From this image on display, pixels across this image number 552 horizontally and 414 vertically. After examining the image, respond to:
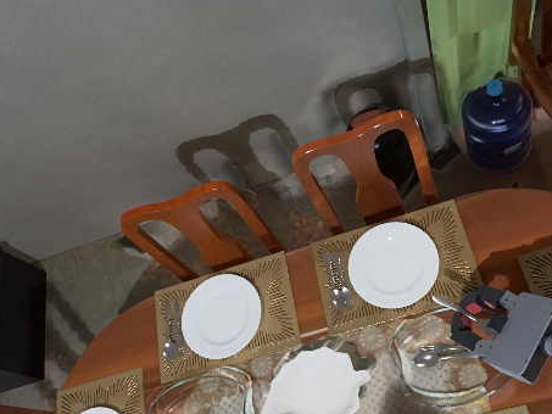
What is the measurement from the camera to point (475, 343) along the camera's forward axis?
126.8 cm

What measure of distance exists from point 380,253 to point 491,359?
0.539 metres

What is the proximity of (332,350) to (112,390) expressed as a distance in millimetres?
718

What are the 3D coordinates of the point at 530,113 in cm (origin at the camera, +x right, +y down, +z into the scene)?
(99.6, -36.5, 221.8)

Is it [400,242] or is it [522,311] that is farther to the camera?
[400,242]

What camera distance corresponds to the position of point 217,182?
162.8 centimetres

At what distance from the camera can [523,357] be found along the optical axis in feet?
3.722

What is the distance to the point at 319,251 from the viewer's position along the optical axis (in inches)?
69.27

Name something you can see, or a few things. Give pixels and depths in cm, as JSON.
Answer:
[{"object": "wooden chair", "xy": [191, 221], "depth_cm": 172.3}, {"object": "white ceramic serving dish", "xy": [301, 389], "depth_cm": 158.9}, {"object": "blue plastic water bottle", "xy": [507, 130], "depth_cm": 220.7}]

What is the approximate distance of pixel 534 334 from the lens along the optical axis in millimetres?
1145

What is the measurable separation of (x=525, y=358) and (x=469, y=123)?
4.373ft

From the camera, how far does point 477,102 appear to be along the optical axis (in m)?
2.242

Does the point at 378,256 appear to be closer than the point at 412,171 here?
Yes

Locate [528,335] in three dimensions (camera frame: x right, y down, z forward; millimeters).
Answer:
(519, 265, 1156)

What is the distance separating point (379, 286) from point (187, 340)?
60.1 cm

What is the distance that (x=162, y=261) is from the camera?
1.883m

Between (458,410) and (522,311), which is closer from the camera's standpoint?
(522,311)

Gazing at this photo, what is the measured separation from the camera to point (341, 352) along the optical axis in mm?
1602
